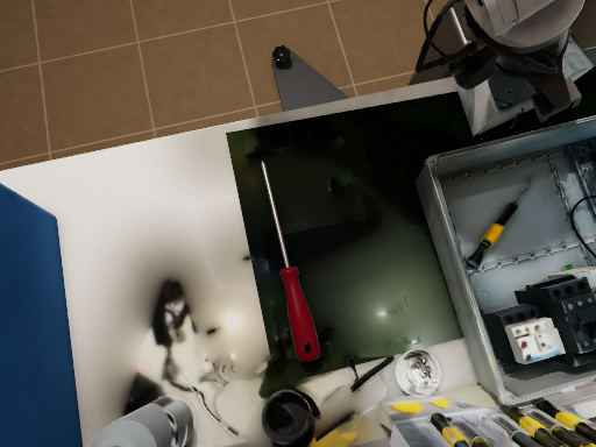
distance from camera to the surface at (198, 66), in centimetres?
~152.6 centimetres
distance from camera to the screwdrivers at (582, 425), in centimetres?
~36.1 centimetres
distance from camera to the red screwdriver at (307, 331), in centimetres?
~47.5 centimetres
